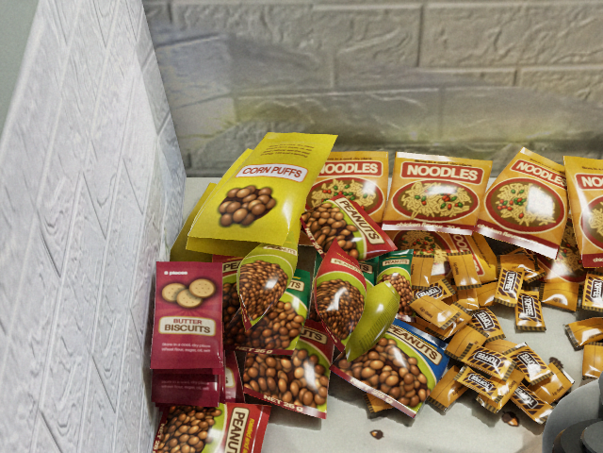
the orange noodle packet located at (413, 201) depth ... 1124 mm
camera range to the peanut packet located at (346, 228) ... 1097 mm
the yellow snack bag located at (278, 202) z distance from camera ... 1062 mm
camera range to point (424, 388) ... 1030 mm
